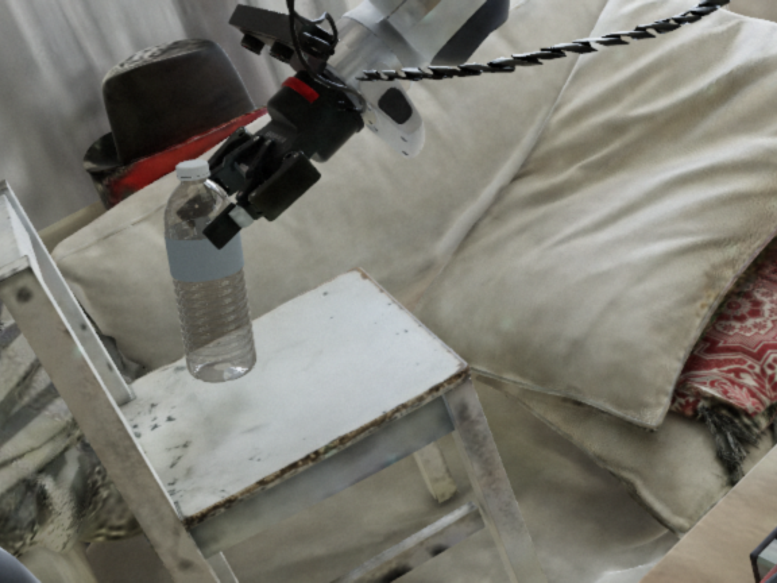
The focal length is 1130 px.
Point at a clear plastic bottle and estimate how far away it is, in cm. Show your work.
Location: (219, 352)
Edge pixels: (193, 180), (226, 381)
Span in the image = sqrt((226 - 193)**2 + (381 - 180)**2) = 204 px
Real span ~ 18.1 cm
Distance from the camera = focal length * real span / span in the image = 1130 * 18.1 / 204 = 100.3 cm
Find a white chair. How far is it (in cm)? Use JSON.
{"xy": [350, 350], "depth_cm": 102.9}
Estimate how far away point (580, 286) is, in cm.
117.4
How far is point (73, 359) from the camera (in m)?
0.817
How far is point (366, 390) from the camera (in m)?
0.958
